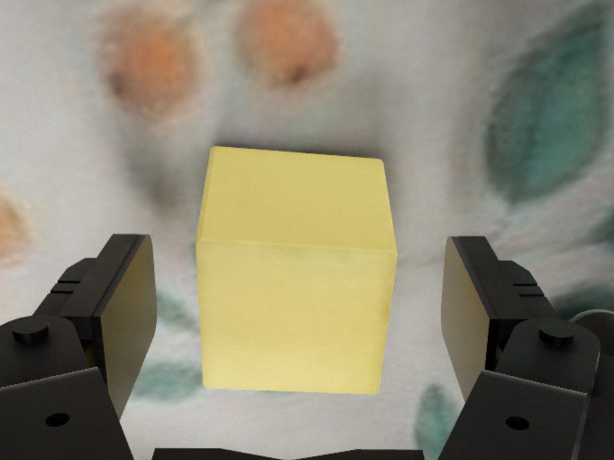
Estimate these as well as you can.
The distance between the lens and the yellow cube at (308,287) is 5.4 inches.
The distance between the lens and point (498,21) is 5.8 inches.
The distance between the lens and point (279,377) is 5.9 inches.
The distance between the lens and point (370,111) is 6.2 inches.
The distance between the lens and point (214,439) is 8.4 inches.
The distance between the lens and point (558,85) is 6.1 inches.
